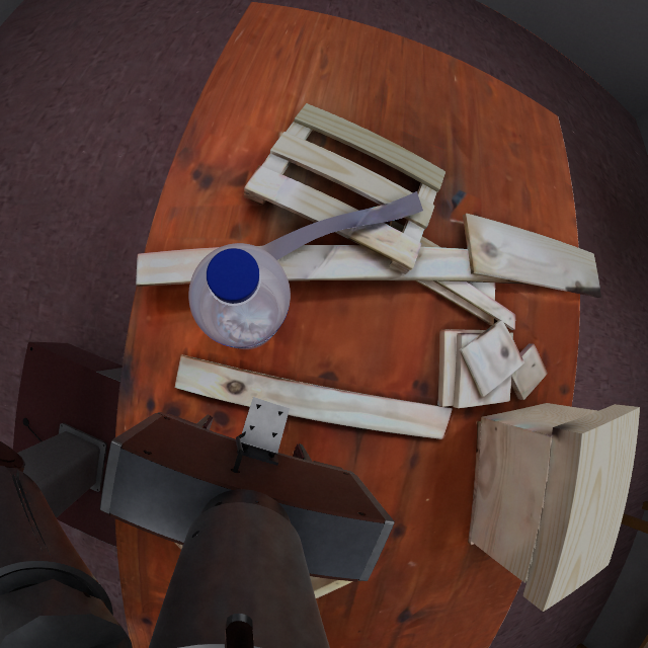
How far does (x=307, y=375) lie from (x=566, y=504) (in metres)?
0.388

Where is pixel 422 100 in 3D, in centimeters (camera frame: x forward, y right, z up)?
(53.0, 19.0, 43.1)

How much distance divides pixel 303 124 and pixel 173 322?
35.1 cm

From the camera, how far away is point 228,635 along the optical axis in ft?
0.198

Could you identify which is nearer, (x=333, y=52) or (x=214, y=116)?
(x=214, y=116)

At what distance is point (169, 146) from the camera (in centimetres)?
122.6

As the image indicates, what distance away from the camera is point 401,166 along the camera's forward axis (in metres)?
0.465

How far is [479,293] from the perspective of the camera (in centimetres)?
49.5

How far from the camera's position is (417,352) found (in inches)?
19.13

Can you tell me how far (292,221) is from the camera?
46.2cm

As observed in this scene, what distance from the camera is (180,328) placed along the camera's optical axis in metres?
0.421

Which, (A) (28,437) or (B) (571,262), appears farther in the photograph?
(A) (28,437)

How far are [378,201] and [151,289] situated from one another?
0.338m

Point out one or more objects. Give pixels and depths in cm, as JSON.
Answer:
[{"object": "flat purple-grey strip", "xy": [382, 215], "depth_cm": 43.4}, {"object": "large wooden box", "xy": [535, 523], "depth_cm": 33.8}, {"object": "long pine strip", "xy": [379, 411], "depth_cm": 45.8}]

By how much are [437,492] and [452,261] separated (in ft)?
1.212

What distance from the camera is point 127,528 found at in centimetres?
37.9

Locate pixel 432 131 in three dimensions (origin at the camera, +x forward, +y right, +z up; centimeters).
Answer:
(52.6, 20.0, 35.5)

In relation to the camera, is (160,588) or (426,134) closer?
(160,588)
